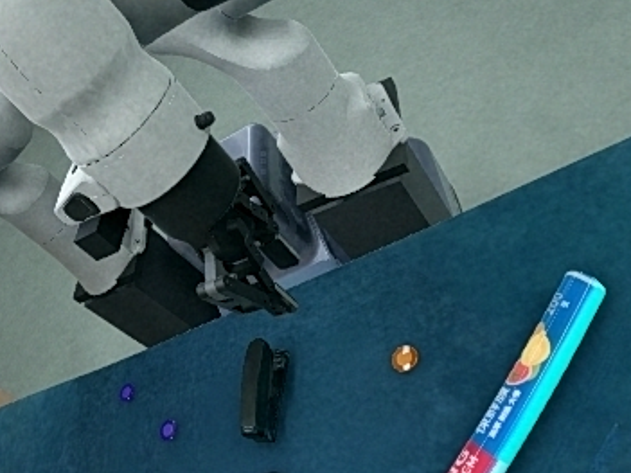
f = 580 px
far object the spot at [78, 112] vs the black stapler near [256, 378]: The black stapler near [256, 378]
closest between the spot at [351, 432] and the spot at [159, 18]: The spot at [159, 18]
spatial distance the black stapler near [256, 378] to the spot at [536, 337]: 32 centimetres
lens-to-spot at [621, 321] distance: 51 centimetres
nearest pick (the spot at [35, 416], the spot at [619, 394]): The spot at [619, 394]
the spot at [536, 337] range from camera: 51 centimetres
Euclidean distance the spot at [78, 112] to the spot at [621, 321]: 50 centimetres
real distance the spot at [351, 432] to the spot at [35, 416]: 64 centimetres
